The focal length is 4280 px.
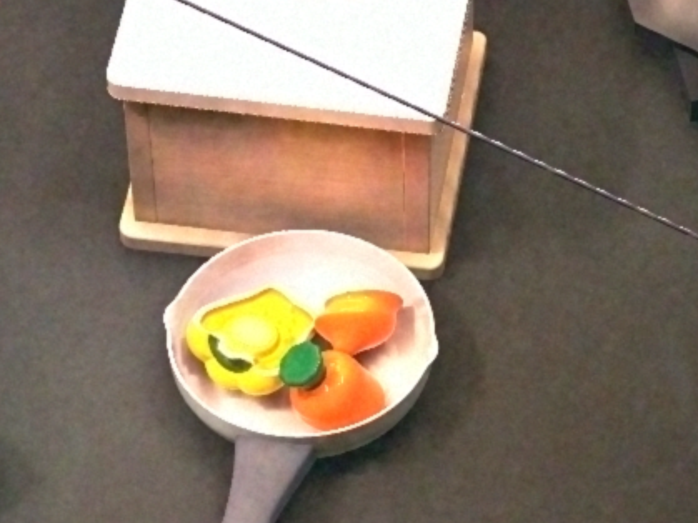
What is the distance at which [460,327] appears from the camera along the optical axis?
6.279ft

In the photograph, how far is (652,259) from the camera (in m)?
1.937

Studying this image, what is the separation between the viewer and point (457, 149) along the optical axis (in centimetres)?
196.7

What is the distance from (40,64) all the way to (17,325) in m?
0.159

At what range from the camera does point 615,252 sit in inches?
76.36

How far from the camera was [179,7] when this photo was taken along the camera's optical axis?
6.204ft

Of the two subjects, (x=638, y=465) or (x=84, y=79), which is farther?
(x=84, y=79)

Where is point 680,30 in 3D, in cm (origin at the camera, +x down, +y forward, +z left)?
(-10.7, 198.7, -15.4)

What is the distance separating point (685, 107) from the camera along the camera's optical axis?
1994mm

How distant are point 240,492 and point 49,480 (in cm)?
9.9

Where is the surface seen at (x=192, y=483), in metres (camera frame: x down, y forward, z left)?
(0.097, 1.861, 0.068)

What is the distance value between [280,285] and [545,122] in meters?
0.159

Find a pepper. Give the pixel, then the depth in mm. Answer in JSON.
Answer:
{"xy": [264, 317], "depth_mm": 1890}

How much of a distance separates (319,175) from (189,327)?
0.090 metres

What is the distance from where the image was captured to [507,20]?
2.033 meters

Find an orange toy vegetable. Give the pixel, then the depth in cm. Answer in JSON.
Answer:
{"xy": [347, 395], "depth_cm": 185.7}

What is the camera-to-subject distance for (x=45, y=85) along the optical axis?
79.23 inches

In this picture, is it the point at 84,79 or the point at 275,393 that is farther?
the point at 84,79
